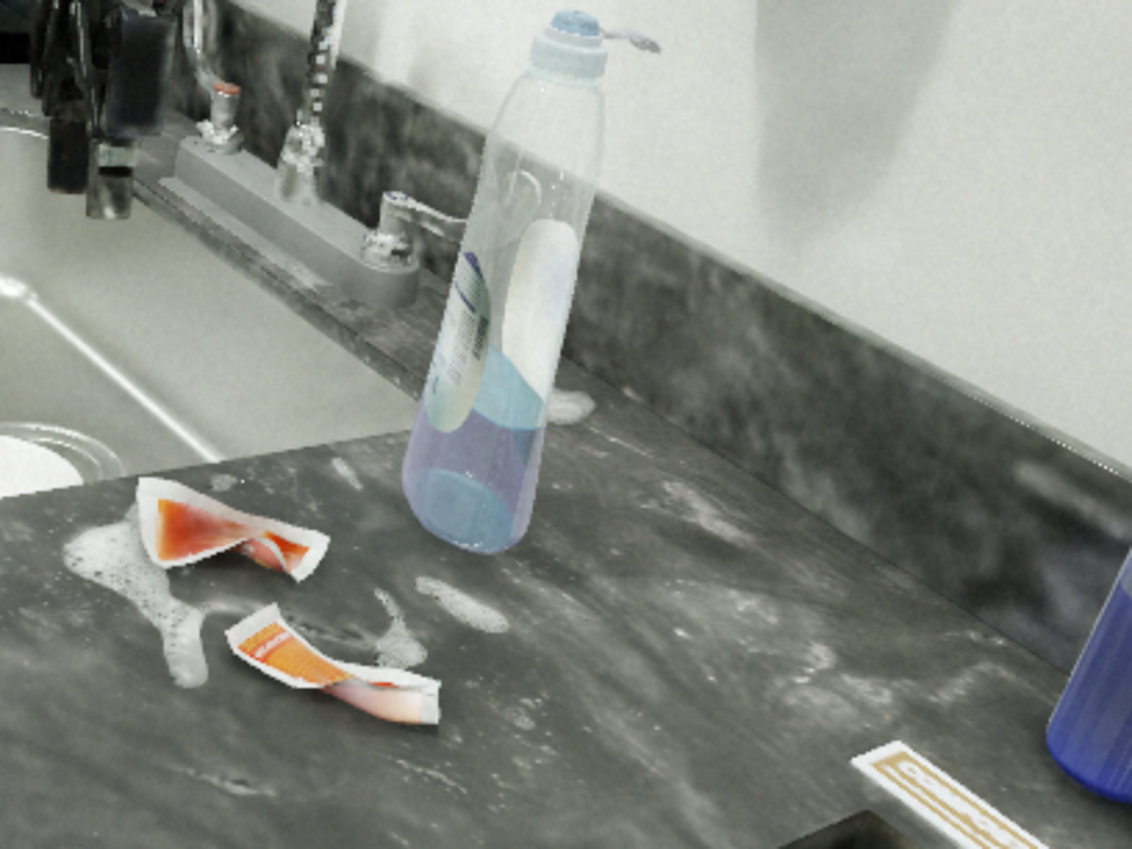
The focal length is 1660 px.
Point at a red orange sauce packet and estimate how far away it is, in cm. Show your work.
Position in the image: (173, 539)
Endpoints: (138, 514), (310, 573)
Apparent size = √((310 − 138)² + (573 − 514)²) = 182 px
Actual size ≈ 8.0 cm
Distance = focal length × actual size / apparent size = 1660 × 8.0 / 182 = 73.0 cm
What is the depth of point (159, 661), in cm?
66.0
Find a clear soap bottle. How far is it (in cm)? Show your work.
Position in the image: (545, 112)
Endpoints: (455, 546), (558, 72)
Apparent size = √((558 − 455)² + (546 − 72)²) = 485 px
Actual size ≈ 21.6 cm
Distance = focal length × actual size / apparent size = 1660 × 21.6 / 485 = 73.9 cm
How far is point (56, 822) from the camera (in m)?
0.57
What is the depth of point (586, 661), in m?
0.72
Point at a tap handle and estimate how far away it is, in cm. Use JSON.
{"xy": [198, 65], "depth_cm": 119.9}
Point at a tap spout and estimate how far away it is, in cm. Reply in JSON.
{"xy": [337, 1], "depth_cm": 104.7}
